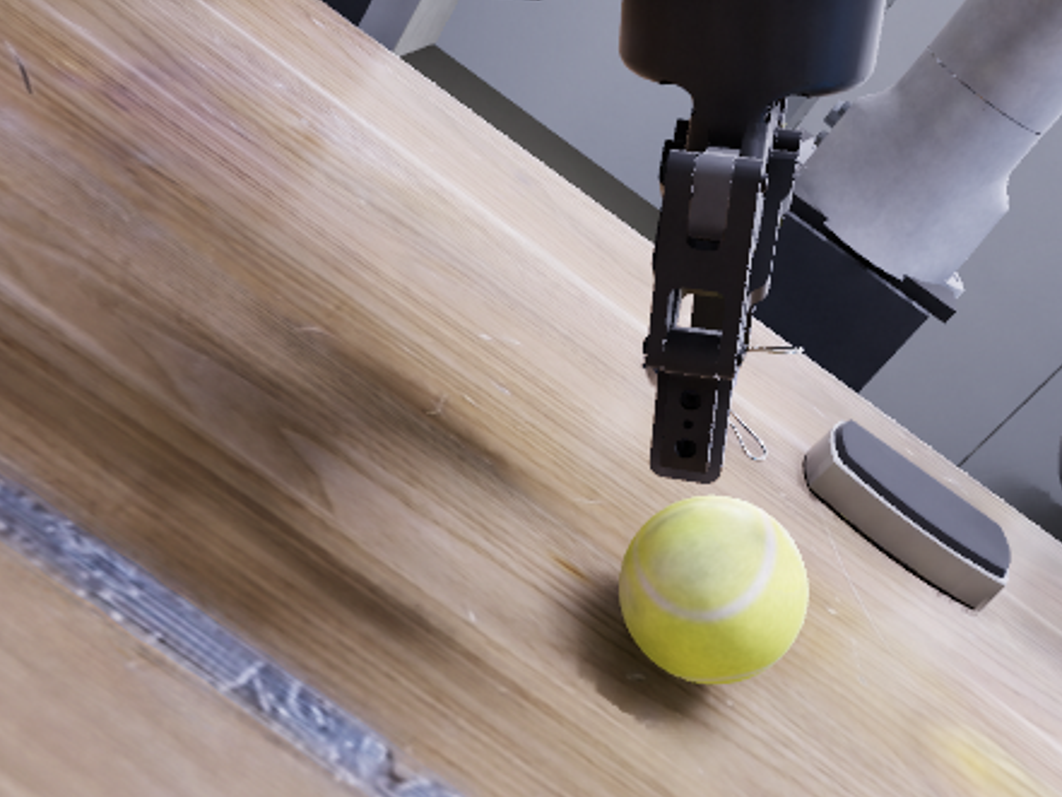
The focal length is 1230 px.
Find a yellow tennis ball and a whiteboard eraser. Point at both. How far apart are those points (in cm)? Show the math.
Yellow tennis ball: at (721, 600), depth ≈ 40.4 cm
Whiteboard eraser: at (959, 555), depth ≈ 60.0 cm
Difference across the image ≈ 15.0 cm
Depth difference = 60.0 - 40.4 = 19.6 cm
Straight-line distance = sqrt(difference across the image^2 + depth difference^2) = sqrt(15.0^2 + 19.6^2) = 24.7 cm
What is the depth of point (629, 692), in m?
0.426
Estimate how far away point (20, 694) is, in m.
0.301
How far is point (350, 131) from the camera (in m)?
0.634
